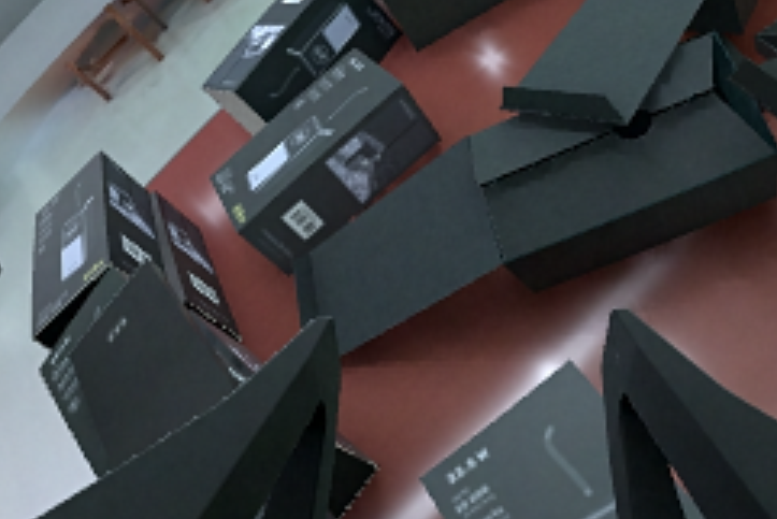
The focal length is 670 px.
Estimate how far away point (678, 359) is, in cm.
8.7
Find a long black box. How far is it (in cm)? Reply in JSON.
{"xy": [420, 240], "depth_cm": 44.0}
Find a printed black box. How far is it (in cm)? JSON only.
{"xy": [356, 159], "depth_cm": 54.2}
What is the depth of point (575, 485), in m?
0.287
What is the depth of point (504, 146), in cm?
41.2
